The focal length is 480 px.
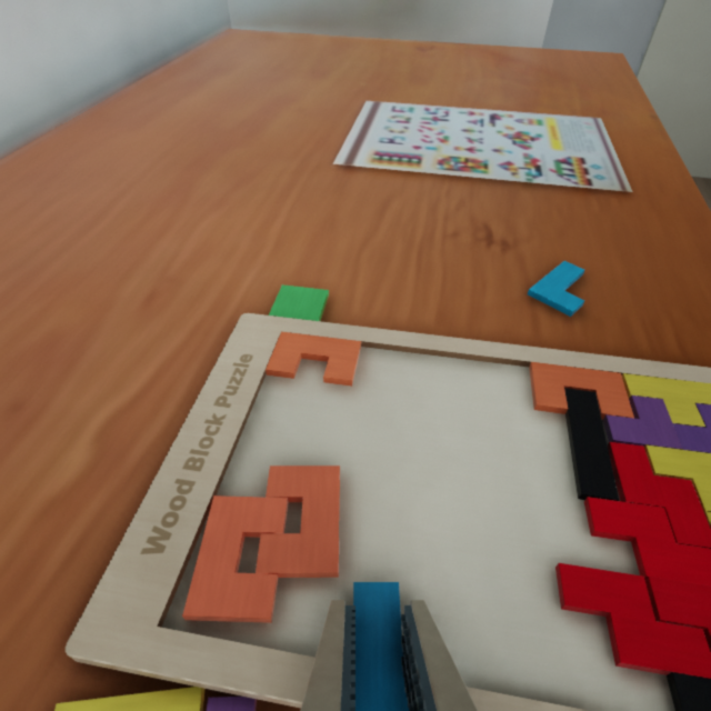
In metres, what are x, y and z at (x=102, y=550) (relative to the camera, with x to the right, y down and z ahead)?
(-0.099, 0.076, 0.189)

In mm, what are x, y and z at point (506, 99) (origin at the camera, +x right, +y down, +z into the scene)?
(174, -297, 559)

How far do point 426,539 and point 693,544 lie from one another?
0.101 m

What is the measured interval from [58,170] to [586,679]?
0.502 metres

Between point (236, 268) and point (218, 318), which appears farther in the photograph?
point (236, 268)

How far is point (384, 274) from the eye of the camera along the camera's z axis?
1.044 ft

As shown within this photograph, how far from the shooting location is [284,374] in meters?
0.246

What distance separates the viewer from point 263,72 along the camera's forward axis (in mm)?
622

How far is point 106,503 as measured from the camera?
0.666 feet

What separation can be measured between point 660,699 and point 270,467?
154 millimetres

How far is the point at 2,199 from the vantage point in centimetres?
38.4

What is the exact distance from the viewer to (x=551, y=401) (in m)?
0.233

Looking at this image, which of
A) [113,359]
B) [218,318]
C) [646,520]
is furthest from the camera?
[218,318]

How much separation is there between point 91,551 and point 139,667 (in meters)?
0.056

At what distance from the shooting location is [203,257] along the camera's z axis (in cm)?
33.1

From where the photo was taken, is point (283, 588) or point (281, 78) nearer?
point (283, 588)

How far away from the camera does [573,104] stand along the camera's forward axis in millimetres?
549
